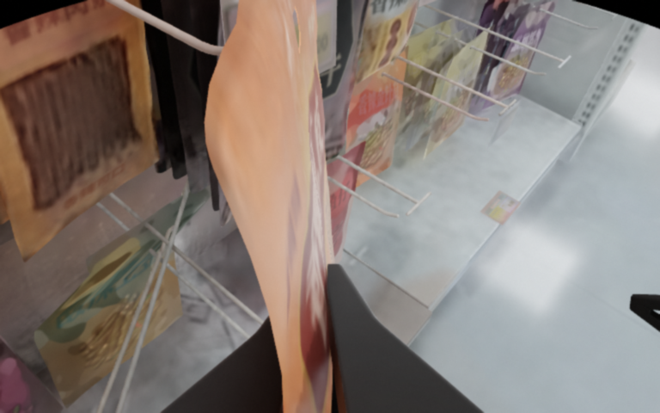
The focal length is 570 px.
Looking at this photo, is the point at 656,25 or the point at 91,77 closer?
the point at 656,25

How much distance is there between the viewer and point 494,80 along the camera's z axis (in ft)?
3.73

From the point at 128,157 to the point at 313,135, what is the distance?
356 millimetres

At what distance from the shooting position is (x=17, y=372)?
1.714ft

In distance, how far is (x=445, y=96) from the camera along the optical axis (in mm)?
960

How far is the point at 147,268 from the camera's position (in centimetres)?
59.4

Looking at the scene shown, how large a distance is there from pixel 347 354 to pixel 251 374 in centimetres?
1.4

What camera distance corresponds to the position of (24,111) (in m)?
0.35

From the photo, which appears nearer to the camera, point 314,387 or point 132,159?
point 314,387

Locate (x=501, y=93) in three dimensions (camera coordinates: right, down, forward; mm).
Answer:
(358, -236, 1187)

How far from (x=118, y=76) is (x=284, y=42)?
0.37m

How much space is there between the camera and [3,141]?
347 millimetres

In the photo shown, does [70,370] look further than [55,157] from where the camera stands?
Yes

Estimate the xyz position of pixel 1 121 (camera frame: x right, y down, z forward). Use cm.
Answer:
(-19.7, -5.1, 34.1)

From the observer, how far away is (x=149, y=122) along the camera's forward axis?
0.48m

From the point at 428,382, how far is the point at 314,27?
0.13 m

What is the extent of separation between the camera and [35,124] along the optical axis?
36.4 centimetres
